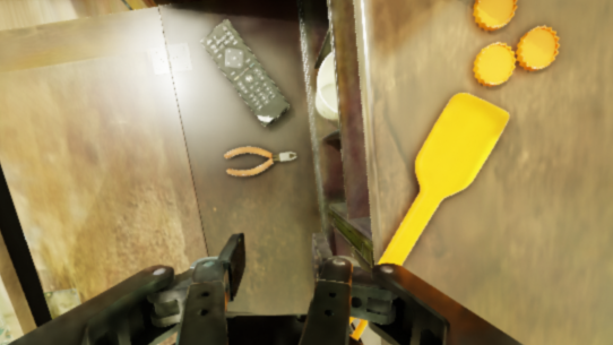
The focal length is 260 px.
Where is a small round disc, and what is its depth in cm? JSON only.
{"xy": [529, 57], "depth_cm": 21.7}
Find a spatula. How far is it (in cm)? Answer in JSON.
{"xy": [463, 148], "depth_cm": 22.1}
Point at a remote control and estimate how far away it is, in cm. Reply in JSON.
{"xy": [239, 63], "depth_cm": 41.9}
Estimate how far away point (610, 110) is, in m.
0.23
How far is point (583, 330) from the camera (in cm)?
27.3
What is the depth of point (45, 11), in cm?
109.6
